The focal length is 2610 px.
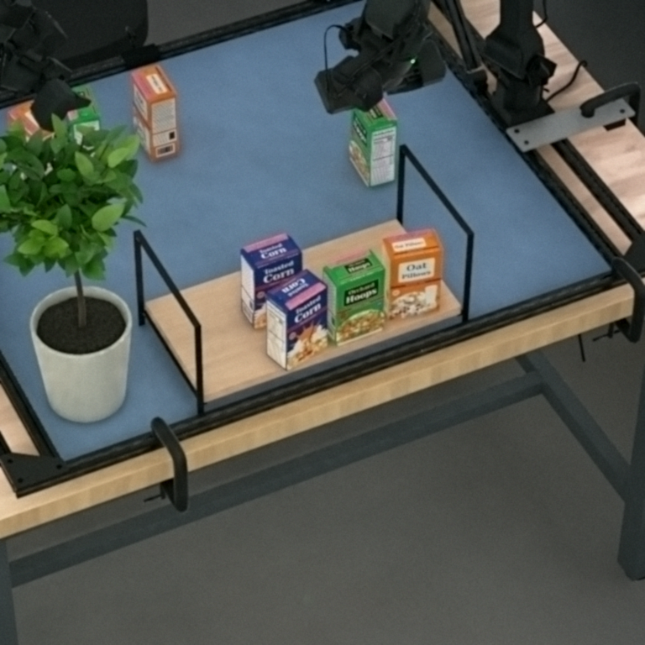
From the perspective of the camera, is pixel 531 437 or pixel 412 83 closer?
pixel 412 83

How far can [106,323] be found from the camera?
136.99 inches

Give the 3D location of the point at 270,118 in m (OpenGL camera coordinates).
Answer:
(-0.080, 0.311, -3.978)

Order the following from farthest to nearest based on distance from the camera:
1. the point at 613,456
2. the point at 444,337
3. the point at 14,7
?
1. the point at 613,456
2. the point at 444,337
3. the point at 14,7

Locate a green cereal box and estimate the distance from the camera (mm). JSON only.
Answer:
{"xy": [375, 171], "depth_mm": 3850}

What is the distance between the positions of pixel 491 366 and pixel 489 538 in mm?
401

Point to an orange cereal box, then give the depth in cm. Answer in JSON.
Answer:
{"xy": [161, 144], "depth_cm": 388.9}

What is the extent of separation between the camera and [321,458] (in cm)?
426.6

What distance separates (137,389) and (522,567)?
3.312 feet

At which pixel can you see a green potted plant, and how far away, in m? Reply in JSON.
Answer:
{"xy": [71, 323], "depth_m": 3.476}

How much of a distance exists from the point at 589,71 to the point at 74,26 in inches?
46.59

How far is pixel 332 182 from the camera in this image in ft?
12.721

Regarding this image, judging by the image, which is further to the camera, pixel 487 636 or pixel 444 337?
pixel 487 636

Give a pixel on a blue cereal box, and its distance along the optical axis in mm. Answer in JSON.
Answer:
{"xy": [289, 315], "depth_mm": 3466}

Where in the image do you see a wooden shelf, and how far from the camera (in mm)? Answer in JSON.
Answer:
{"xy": [222, 353], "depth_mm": 3563}

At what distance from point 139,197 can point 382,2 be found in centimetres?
48.7

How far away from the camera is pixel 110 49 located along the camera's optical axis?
14.908ft

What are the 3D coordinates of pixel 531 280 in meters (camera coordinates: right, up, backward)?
(0.299, 0.061, -3.735)

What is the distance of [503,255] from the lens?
148.41 inches

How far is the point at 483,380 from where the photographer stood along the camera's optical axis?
4.635 m

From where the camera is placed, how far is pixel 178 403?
11.674 feet

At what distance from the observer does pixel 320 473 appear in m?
4.276
